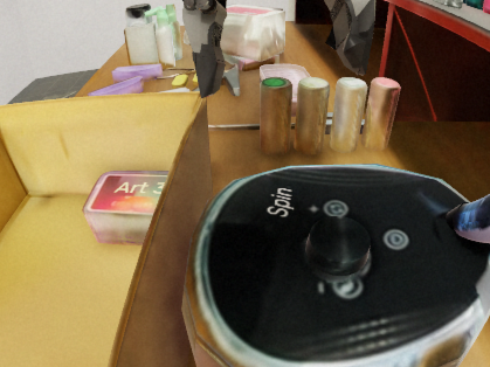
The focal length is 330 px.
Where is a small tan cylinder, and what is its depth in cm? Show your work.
Position in the image: (312, 130)
Endpoints: (309, 154), (314, 77)
Size in the image = √((314 − 309)² + (154 − 77)²) = 77 px
Real size ≈ 8.2 cm
Distance = focal length × real size ÷ size in the image = 330 × 8.2 ÷ 77 = 35.1 cm
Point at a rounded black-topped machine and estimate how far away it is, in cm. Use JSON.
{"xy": [379, 302], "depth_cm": 11.8}
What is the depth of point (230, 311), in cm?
11.6
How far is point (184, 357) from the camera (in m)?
0.174
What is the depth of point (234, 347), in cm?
10.6
